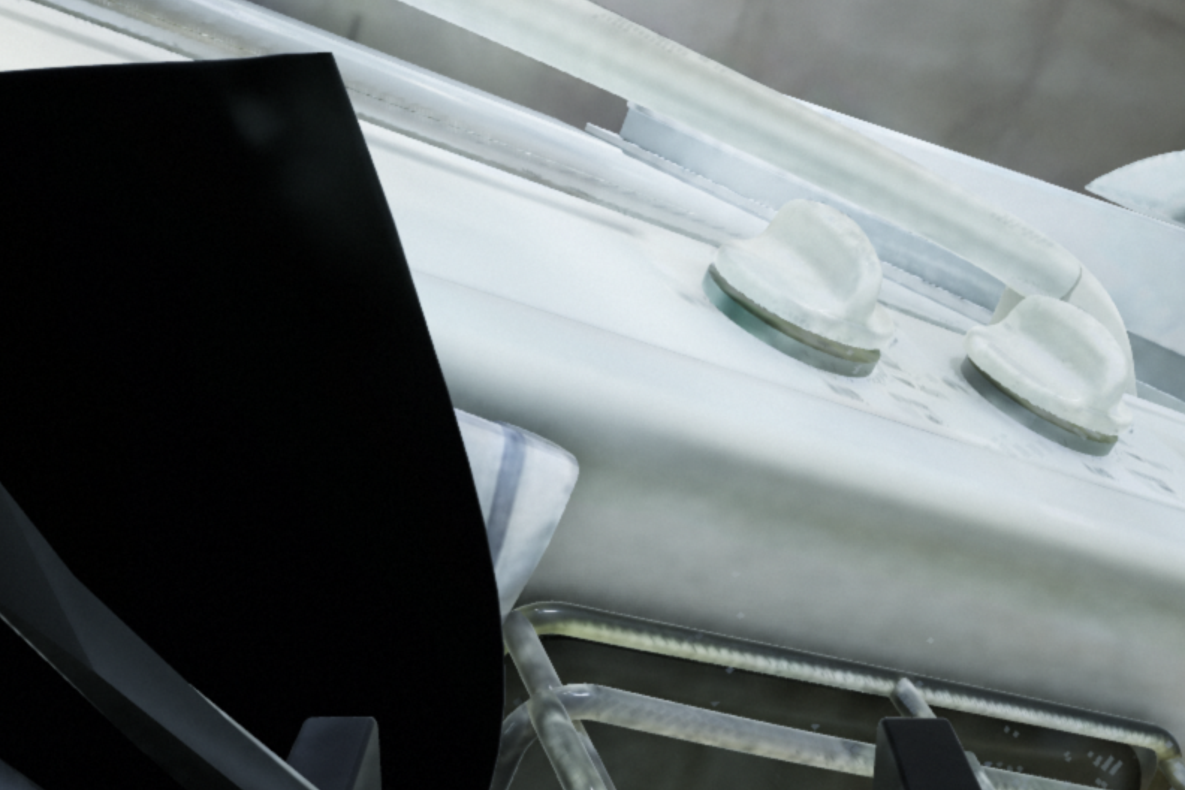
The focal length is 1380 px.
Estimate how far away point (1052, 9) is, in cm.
133.0
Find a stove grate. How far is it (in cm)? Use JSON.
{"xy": [669, 720], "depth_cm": 27.6}
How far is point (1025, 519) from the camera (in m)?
0.327
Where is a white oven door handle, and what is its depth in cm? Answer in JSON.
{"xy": [886, 180], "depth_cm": 43.6}
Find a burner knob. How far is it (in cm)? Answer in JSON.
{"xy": [1061, 349], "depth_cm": 39.7}
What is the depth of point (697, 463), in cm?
28.5
